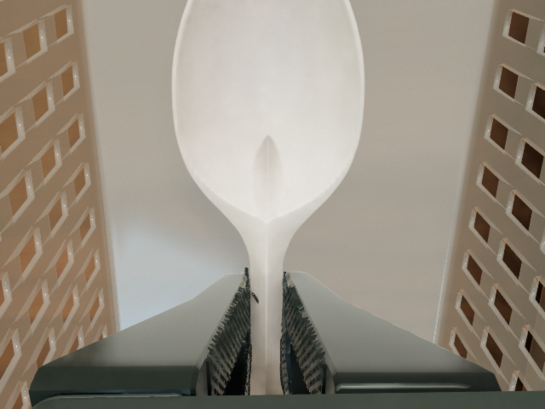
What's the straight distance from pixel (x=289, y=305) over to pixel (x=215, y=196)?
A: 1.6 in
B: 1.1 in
B
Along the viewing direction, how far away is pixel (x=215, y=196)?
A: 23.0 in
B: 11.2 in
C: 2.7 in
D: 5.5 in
D
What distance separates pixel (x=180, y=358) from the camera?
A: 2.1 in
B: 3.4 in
B
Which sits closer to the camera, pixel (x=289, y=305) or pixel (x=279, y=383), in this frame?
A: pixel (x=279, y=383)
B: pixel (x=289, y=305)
B
